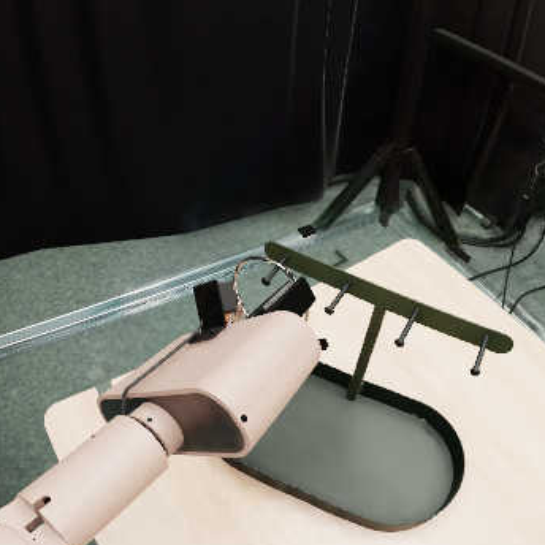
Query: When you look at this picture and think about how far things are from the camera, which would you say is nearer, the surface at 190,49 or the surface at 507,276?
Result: I'd say the surface at 190,49.
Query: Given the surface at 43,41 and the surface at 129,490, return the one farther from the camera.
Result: Farther: the surface at 43,41
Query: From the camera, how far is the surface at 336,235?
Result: 5.7 feet.
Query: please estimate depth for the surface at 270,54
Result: Depth: 4.6 feet.
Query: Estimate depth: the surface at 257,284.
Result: 5.2 feet or so.
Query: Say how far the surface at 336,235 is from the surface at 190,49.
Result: About 2.6 feet apart.
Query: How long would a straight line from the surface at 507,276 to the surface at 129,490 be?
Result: It's about 5.3 feet.
